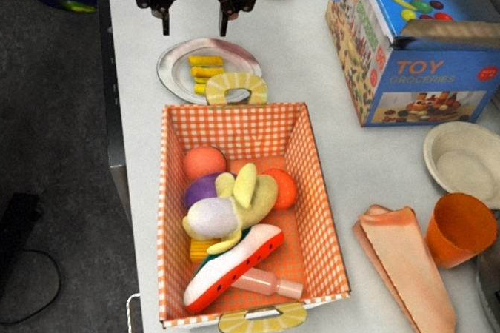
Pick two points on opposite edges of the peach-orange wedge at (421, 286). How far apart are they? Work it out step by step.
True size ≈ 6.1 cm
Edges: (397, 302), (439, 276)
Apparent size = √((439 - 397)² + (302 - 276)²) = 49 px
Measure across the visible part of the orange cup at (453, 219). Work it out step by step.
True size ≈ 7.8 cm
Edges: (442, 196), (472, 256)
Apparent size = √((472 - 442)² + (256 - 196)²) = 67 px
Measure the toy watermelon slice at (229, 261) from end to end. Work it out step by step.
True size ≈ 12.2 cm
Edges: (183, 300), (272, 225)
Apparent size = √((272 - 183)² + (300 - 225)²) = 116 px
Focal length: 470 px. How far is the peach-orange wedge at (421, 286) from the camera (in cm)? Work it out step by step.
Depth = focal length · true size / apparent size = 470 · 6.1 / 49 = 58.5 cm
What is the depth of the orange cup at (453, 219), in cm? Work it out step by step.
Depth = focal length · true size / apparent size = 470 · 7.8 / 67 = 54.7 cm
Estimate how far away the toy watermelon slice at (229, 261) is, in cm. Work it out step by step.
Depth = focal length · true size / apparent size = 470 · 12.2 / 116 = 49.4 cm
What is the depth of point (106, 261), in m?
1.431
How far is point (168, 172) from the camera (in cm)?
52.8
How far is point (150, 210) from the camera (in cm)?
59.7
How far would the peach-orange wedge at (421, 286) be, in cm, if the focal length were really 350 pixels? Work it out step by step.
Depth = focal length · true size / apparent size = 350 · 6.1 / 49 = 43.6 cm
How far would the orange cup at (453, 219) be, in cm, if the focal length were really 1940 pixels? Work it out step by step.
Depth = focal length · true size / apparent size = 1940 · 7.8 / 67 = 225.9 cm
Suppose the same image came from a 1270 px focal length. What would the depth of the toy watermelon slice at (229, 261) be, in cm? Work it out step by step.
Depth = focal length · true size / apparent size = 1270 · 12.2 / 116 = 133.6 cm
